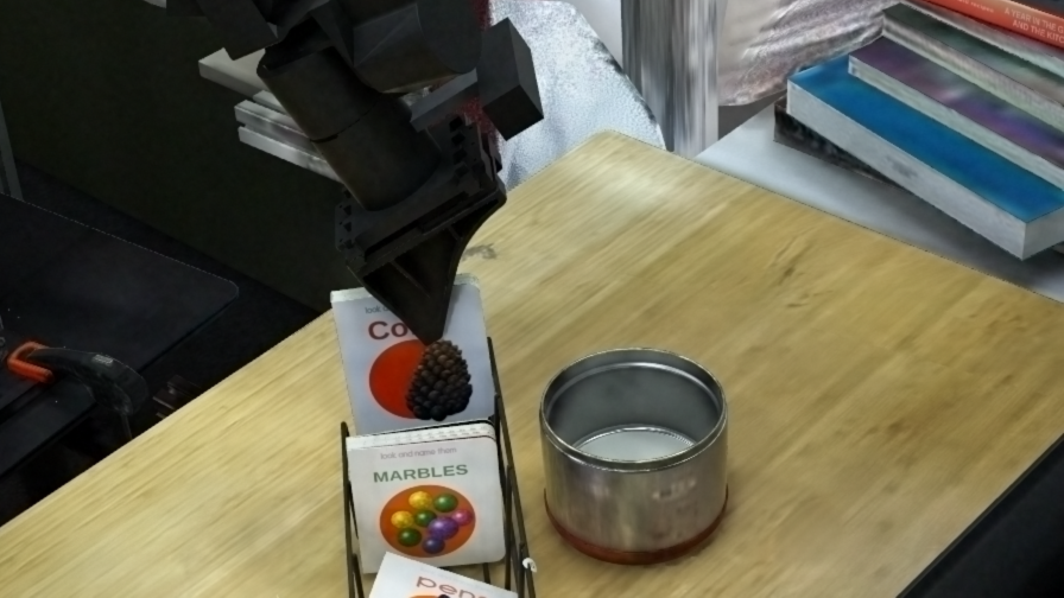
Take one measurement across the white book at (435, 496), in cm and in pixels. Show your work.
Actual size ≈ 8.9 cm
Edges: (353, 508), (499, 488)
Size in pixels = √((499 - 353)² + (508 - 488)²) = 147 px
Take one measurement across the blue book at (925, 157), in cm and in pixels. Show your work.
Actual size ≈ 6.0 cm
Edges: (905, 189), (945, 126)
Size in pixels = √((945 - 905)² + (189 - 126)²) = 75 px
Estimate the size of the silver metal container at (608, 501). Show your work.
Actual size ≈ 14.1 cm
Edges: (633, 347), (633, 565)
Size in pixels = 565 - 347 = 218 px
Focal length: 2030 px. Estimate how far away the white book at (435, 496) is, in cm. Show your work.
Depth = focal length × actual size / size in pixels = 2030 × 8.9 / 147 = 122.9 cm
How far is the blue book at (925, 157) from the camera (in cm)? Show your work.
Depth = focal length × actual size / size in pixels = 2030 × 6.0 / 75 = 162.4 cm
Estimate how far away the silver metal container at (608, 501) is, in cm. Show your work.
Depth = focal length × actual size / size in pixels = 2030 × 14.1 / 218 = 131.3 cm
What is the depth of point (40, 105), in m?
3.058
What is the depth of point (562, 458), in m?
1.225
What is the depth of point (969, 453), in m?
1.314
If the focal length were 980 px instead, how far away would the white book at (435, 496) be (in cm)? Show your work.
Depth = focal length × actual size / size in pixels = 980 × 8.9 / 147 = 59.3 cm
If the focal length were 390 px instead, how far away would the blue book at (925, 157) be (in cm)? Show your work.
Depth = focal length × actual size / size in pixels = 390 × 6.0 / 75 = 31.2 cm
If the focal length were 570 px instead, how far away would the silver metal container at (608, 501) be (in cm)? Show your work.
Depth = focal length × actual size / size in pixels = 570 × 14.1 / 218 = 36.9 cm
